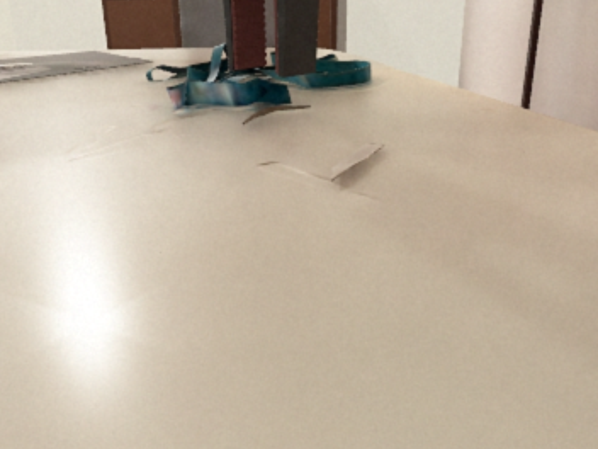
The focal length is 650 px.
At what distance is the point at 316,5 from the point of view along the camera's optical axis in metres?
0.342

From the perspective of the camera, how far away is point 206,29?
0.982 metres

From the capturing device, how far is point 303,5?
0.337 meters

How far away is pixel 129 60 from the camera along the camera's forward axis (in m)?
0.691

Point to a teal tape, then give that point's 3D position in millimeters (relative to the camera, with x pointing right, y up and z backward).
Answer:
(250, 92), at (-33, 83, -418)

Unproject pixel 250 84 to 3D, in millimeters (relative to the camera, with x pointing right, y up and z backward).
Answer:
(-33, 88, -418)

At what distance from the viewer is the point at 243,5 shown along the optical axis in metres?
0.366

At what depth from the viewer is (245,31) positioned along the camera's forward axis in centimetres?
37.1

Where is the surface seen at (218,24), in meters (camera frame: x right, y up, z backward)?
(-0.123, 0.292, -0.970)

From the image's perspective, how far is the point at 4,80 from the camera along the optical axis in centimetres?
57.2

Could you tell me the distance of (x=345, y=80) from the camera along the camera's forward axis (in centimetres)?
48.1
